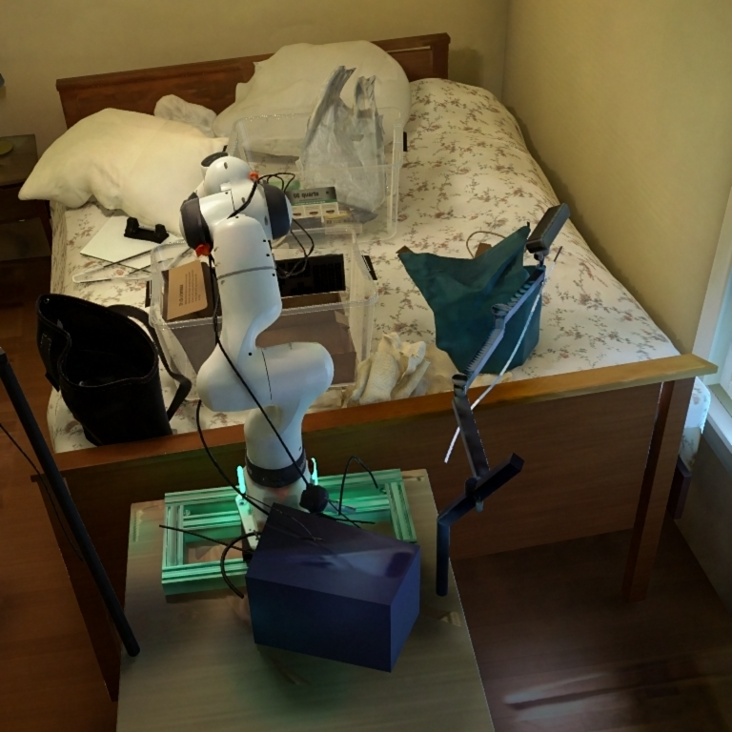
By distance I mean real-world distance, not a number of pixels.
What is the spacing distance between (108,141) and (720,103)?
1805 millimetres

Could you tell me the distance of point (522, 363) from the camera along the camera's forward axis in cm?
245.7

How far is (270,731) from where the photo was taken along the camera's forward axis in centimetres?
167.9

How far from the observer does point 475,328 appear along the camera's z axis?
2343 mm

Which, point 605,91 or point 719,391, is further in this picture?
point 605,91

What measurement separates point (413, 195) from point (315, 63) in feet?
2.150

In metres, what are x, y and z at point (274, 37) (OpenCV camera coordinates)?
(-0.363, -1.309, 3.863)

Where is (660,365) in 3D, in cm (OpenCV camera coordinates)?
(68.7, -0.1, 226.4)

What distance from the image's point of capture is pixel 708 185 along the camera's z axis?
100.34 inches

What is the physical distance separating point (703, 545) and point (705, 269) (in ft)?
2.757

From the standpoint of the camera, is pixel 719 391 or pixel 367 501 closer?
pixel 367 501

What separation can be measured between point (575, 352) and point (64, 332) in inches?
48.99

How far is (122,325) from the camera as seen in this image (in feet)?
7.219

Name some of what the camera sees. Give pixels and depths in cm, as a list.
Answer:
- black tote bag [120, 359]: 224.6 cm
- grey plastic bag [349, 144]: 297.1 cm

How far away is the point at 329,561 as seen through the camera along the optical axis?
5.665ft

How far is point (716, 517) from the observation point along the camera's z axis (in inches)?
109.40

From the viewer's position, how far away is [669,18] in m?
2.625

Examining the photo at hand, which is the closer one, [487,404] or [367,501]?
[367,501]
